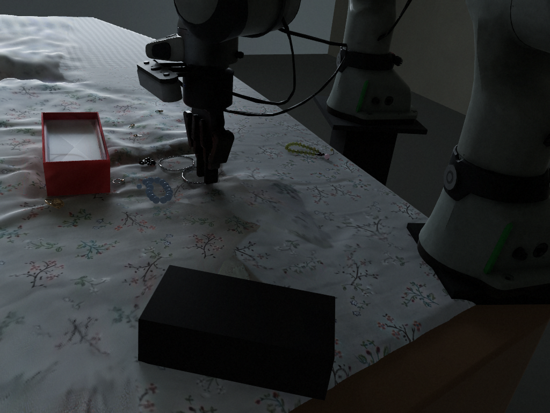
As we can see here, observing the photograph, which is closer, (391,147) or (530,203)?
(530,203)

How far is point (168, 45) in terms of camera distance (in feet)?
2.316

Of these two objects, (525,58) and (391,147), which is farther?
(391,147)

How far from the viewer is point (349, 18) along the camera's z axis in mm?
1115

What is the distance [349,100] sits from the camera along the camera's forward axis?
3.817 ft

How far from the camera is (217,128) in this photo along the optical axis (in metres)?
0.740

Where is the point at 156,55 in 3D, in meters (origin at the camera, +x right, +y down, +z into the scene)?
(-0.171, -0.219, 0.719)

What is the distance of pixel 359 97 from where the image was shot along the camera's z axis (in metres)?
1.148

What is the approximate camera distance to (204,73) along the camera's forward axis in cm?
70.7

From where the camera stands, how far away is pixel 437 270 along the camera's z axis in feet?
2.224

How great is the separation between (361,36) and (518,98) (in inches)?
23.67

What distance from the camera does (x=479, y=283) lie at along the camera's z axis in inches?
25.35

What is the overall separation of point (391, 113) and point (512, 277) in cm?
62.7

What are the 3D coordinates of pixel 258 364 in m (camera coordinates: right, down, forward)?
(-0.015, 0.148, 0.466)

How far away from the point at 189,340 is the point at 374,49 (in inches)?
33.89

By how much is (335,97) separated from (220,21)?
0.667 metres

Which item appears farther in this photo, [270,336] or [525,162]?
[525,162]

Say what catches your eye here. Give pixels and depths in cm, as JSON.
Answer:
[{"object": "green bead bracelet", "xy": [289, 150], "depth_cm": 97.1}, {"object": "black box", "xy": [261, 336], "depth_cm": 46.5}, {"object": "light blue bead bracelet", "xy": [168, 190], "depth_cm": 78.0}, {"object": "red open gift box", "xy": [63, 144], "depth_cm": 81.5}]
